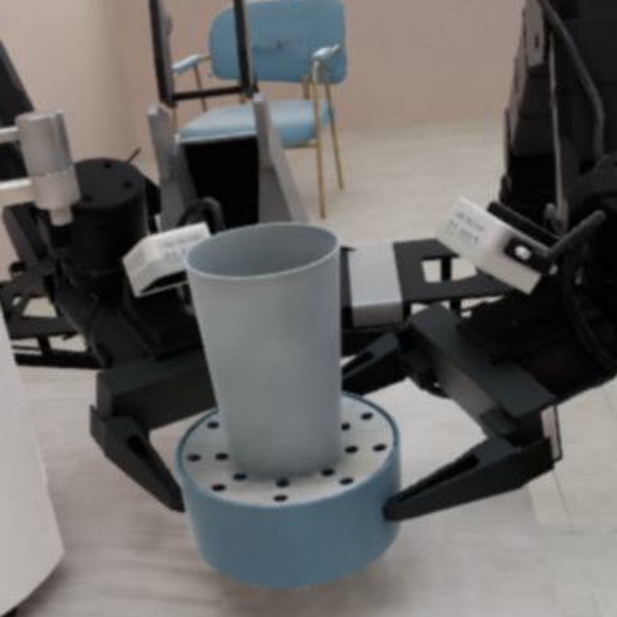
As the crow flies, the point at (518, 186) to the blue grey round drip tray located at (252, 529) is 64.8 cm.
Looking through the camera, the grey cup located at (271, 292) is about 40.5 cm away.
The distance from the camera to the blue grey round drip tray located at (252, 529) comes out to 43.1 cm.
The difference in camera distance, the point at (98, 176) minus the silver perforated disc located at (383, 433), is 8.8 cm.
In the real scene, the silver perforated disc located at (383, 433) and the grey cup located at (271, 292) are separated by 11.7 cm, point to point.
Seen from the camera, the point at (541, 315) lies at a depth of 48.8 cm.
